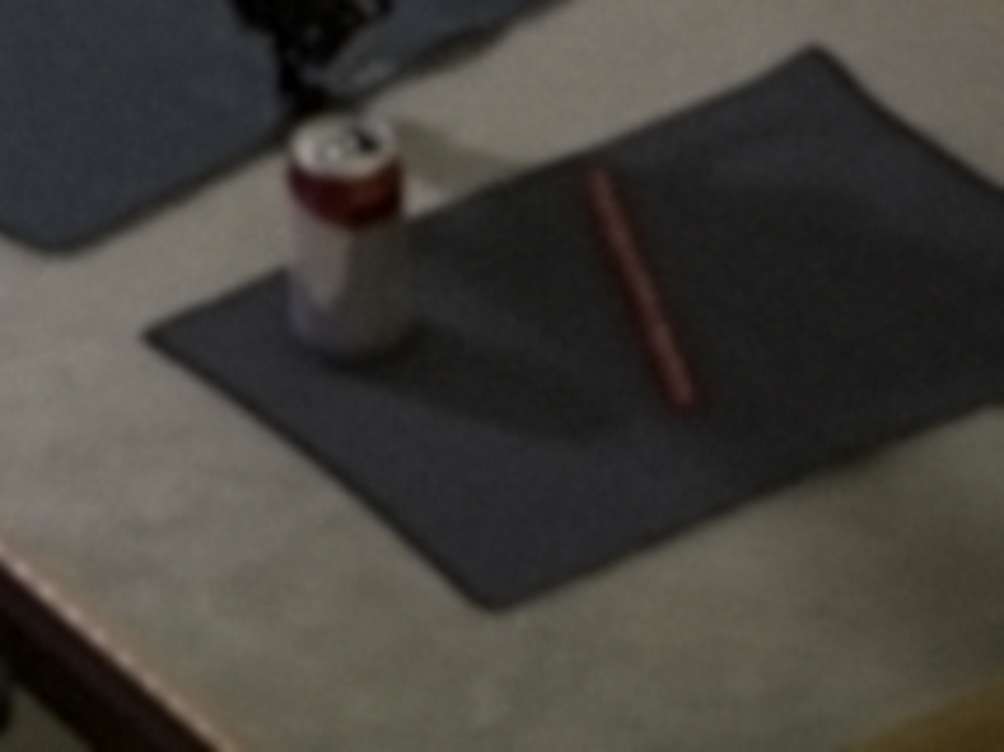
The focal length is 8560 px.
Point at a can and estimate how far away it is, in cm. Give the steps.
Location: (351, 271)
Opposite edges: (341, 119), (354, 359)
Apparent size = √((354 - 341)² + (359 - 119)²) = 240 px
Physical size ≈ 12.7 cm
Depth = focal length · physical size / apparent size = 8560 · 12.7 / 240 = 453.0 cm
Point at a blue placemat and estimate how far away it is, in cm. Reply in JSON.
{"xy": [886, 281], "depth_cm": 456.0}
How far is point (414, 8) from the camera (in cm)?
482.6
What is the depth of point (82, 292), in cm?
461.0
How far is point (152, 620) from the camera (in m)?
4.346
